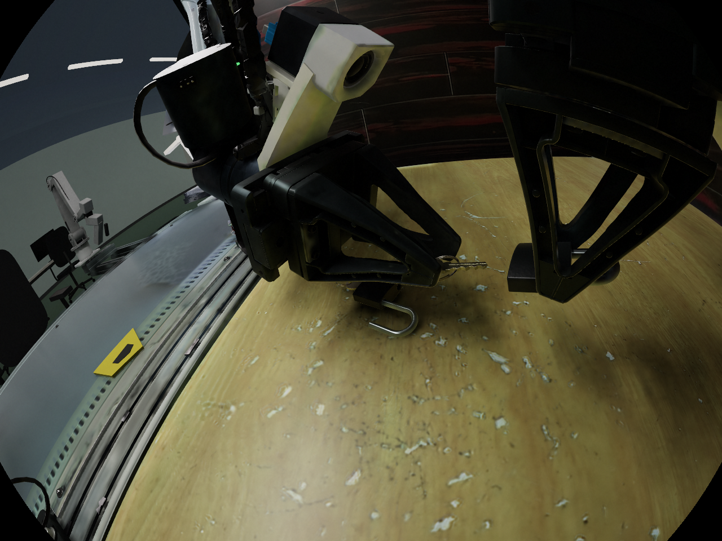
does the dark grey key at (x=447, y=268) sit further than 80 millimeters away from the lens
Yes.
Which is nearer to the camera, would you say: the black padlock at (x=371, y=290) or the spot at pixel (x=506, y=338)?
The spot at pixel (x=506, y=338).
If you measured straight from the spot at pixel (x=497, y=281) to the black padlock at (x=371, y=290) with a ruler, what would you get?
108 millimeters.
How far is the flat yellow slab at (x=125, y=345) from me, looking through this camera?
229 millimeters.
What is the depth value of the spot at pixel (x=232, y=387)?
179 millimeters.
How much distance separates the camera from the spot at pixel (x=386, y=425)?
138 millimeters.
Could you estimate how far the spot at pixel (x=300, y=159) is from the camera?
145 millimeters.
